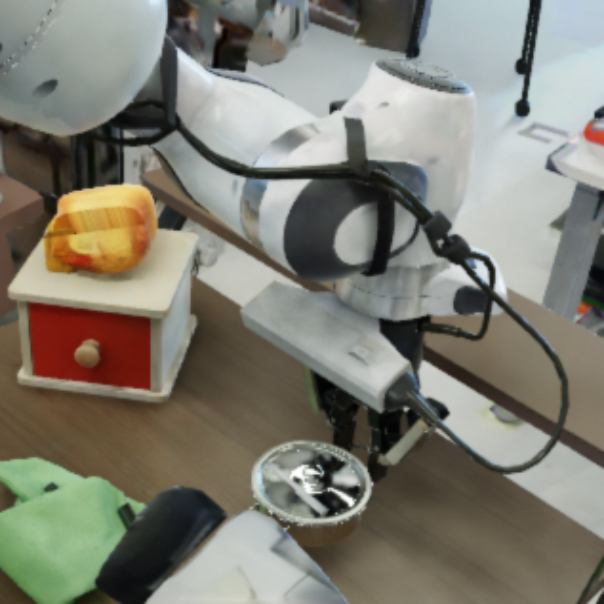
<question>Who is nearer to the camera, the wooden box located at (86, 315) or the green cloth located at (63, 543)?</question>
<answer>the green cloth</answer>
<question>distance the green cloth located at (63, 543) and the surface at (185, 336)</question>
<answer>331 millimeters</answer>
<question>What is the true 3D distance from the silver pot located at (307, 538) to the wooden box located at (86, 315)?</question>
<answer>314 millimeters</answer>
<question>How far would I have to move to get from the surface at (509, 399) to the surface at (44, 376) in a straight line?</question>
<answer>454 millimeters</answer>
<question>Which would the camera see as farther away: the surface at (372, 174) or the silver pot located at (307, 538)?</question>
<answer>the silver pot located at (307, 538)</answer>
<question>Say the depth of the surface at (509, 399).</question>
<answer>831 millimeters</answer>
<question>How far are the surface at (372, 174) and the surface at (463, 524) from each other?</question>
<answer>405 millimeters</answer>
